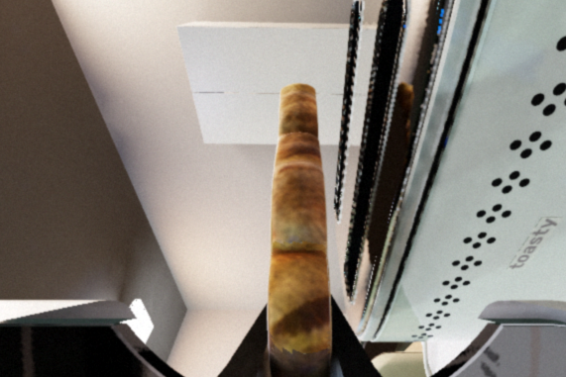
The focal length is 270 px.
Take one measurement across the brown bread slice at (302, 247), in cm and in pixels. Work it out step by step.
Physical size ≈ 2.0 cm
Edge pixels: (269, 247), (326, 247)
Size in pixels = 326 − 269 = 57 px
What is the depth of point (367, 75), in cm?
15.1
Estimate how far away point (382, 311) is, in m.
0.157
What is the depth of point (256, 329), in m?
0.091
